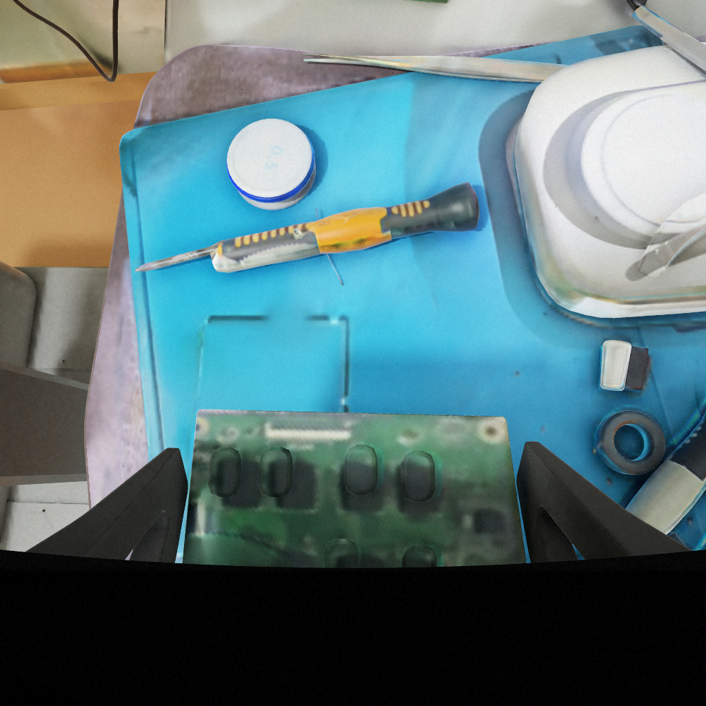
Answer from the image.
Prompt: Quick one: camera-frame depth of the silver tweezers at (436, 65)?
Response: 22cm

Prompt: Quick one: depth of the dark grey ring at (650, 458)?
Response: 19cm

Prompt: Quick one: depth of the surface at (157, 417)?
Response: 21cm

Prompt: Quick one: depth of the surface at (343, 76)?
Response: 23cm

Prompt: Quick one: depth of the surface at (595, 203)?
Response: 19cm

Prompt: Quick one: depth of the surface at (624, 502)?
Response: 19cm

